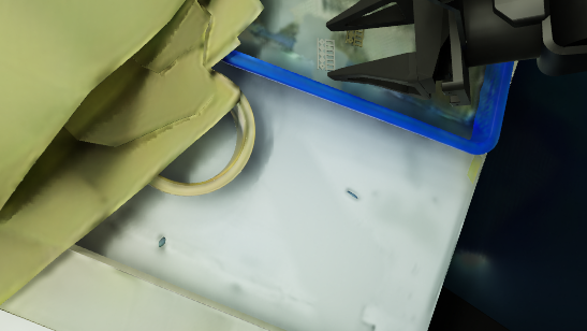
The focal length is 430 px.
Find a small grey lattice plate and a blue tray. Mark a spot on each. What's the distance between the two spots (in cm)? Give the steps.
Small grey lattice plate: at (321, 55), depth ≈ 36.9 cm
Blue tray: at (480, 143), depth ≈ 38.1 cm
Difference across the image ≈ 16.1 cm
Depth difference = 38.1 - 36.9 = 1.2 cm
Straight-line distance = √(difference across the image² + depth difference²) = √(16.1² + 1.2²) = 16.1 cm
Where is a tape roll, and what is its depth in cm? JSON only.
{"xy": [159, 183], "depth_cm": 30.4}
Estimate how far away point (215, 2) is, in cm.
32.2
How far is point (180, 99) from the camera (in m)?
0.306
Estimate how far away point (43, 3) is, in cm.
25.2
